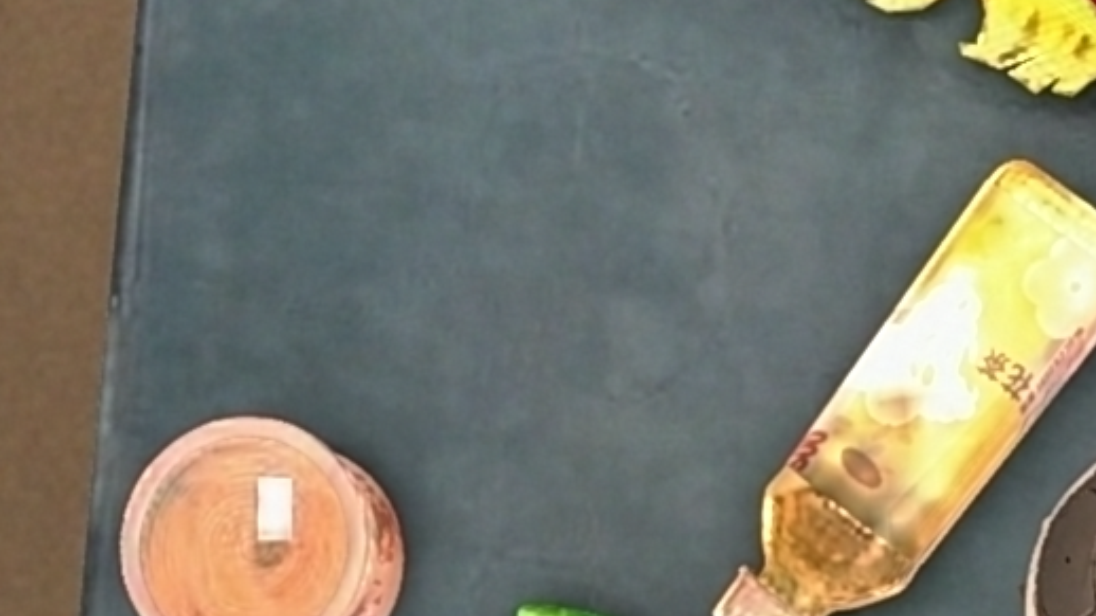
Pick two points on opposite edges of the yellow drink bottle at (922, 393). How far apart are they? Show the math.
Real size ≈ 6.1 cm
Edge pixels: (866, 351), (1007, 456)
Apparent size = √((1007 - 866)² + (456 - 351)²) = 176 px
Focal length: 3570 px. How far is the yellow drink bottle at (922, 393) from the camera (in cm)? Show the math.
Depth = focal length · real size / apparent size = 3570 · 6.1 / 176 = 123.7 cm
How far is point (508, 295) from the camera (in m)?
1.291
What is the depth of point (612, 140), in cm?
129.5
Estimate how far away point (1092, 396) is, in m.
1.259
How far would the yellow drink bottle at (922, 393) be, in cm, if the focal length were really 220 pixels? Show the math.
Depth = focal length · real size / apparent size = 220 · 6.1 / 176 = 7.6 cm
